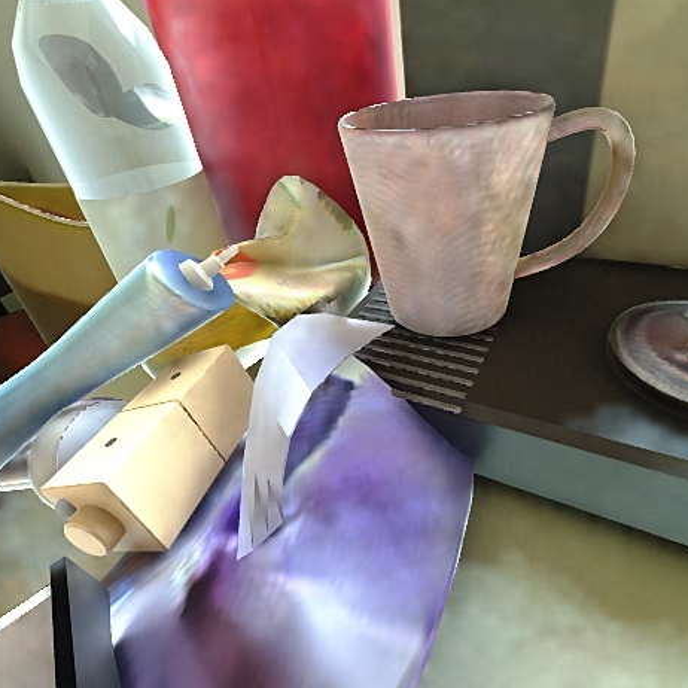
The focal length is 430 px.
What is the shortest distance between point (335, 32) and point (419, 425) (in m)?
0.254

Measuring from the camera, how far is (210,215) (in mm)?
320

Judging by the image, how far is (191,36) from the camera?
270 millimetres

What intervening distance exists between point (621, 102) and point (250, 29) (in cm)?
22.5

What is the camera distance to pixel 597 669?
15.7 centimetres

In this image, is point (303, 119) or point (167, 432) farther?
point (303, 119)

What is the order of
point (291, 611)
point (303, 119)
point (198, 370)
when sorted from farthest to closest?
point (303, 119), point (198, 370), point (291, 611)

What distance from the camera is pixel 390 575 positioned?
13.9 centimetres

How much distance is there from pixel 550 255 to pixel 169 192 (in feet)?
0.788

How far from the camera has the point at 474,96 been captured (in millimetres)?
223

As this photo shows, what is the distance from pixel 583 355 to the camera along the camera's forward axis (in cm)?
21.0

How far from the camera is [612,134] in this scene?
167mm

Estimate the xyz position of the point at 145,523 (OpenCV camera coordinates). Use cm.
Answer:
(-6.1, 5.5, 14.4)

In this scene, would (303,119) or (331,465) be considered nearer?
(331,465)

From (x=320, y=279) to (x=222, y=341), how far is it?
0.073 meters

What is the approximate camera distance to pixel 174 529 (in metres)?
0.153

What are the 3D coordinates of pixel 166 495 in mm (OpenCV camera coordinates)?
(-58, 49, 152)
